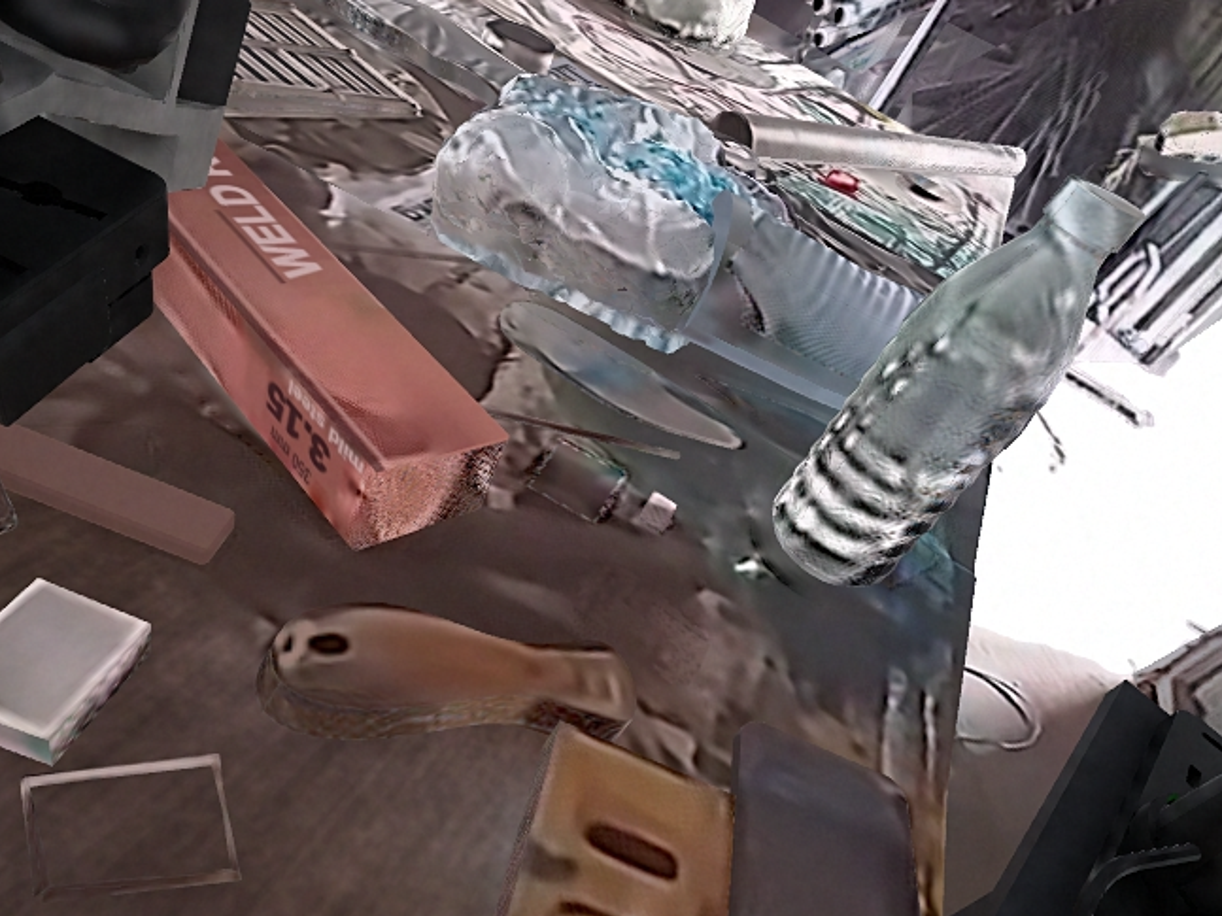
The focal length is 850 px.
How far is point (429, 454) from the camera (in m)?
0.297
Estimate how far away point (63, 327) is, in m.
0.126
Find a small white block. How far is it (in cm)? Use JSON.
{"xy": [61, 633], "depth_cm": 23.2}
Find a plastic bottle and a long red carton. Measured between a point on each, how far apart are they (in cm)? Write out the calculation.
Plastic bottle: pixel (945, 348), depth ≈ 32.0 cm
Long red carton: pixel (323, 388), depth ≈ 30.3 cm
Gap across the image ≈ 22.9 cm
Depth gap = 32.0 − 30.3 = 1.7 cm
Straight-line distance = √(gap across the image² + depth gap²) = √(22.9² + 1.7²) = 23.0 cm
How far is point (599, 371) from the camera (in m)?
0.452
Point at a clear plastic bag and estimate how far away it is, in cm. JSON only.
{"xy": [609, 189], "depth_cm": 47.8}
